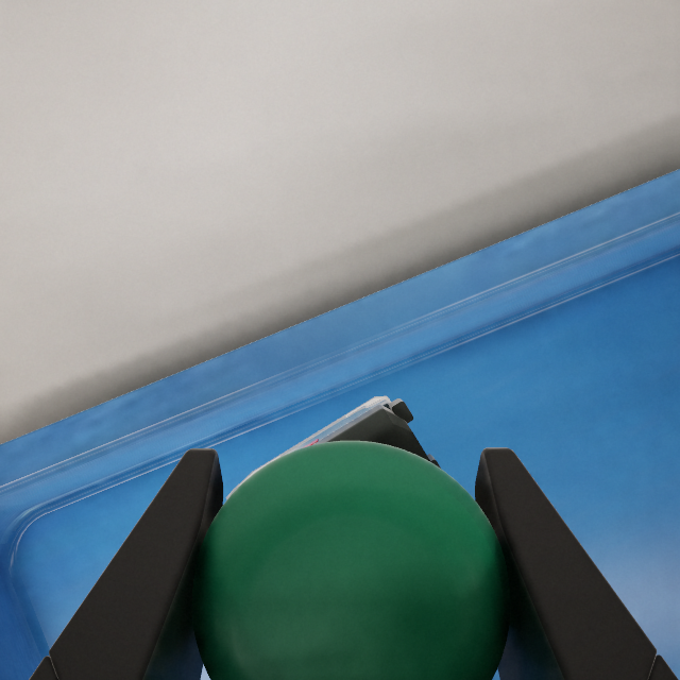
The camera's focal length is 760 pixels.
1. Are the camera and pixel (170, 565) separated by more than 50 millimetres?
yes
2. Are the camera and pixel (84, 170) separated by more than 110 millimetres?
yes
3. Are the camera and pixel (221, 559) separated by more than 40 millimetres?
yes
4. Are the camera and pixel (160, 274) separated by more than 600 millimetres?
no
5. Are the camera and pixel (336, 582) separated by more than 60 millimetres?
yes
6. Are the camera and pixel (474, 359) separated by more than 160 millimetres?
yes
